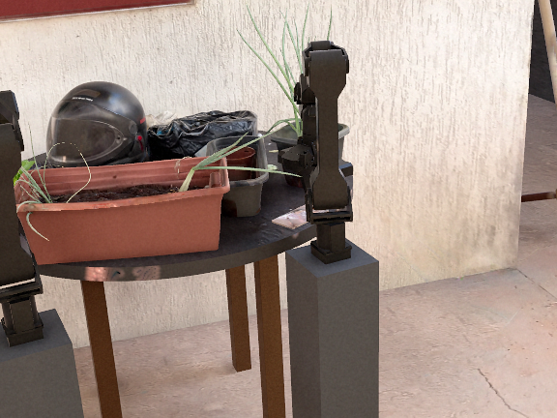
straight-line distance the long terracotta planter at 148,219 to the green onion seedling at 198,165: 0.15m
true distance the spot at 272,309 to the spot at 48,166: 0.70m
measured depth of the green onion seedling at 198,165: 1.64m
